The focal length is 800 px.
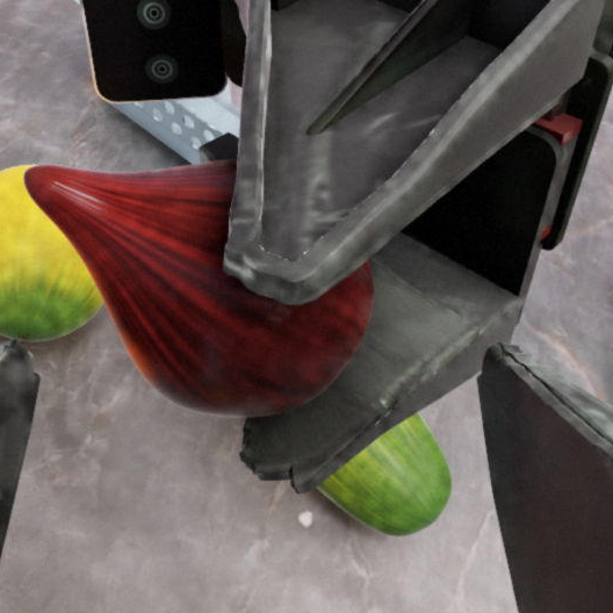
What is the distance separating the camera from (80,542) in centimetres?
32.1

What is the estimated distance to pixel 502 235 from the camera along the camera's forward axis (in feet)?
0.623

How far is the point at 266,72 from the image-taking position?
14.3cm

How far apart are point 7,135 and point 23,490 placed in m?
0.215

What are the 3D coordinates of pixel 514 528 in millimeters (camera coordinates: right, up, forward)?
(35, -38, 137)

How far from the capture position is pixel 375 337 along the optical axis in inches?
7.06

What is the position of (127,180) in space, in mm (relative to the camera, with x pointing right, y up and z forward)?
(-29, 21, 131)

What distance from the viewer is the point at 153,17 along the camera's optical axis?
23.6 cm

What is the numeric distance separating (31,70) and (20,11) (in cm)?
6.0

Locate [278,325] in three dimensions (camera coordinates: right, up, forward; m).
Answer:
(-0.005, -0.003, 0.128)

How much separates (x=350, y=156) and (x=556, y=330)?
398 millimetres

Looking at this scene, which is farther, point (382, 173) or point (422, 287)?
point (422, 287)

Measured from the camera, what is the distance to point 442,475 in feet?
1.120

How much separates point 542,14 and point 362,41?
0.038 m

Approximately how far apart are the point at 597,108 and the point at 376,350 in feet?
0.223

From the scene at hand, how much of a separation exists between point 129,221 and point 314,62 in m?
0.051

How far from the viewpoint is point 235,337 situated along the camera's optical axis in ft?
0.419

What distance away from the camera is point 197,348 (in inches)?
5.10

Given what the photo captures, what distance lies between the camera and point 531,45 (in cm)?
12.9
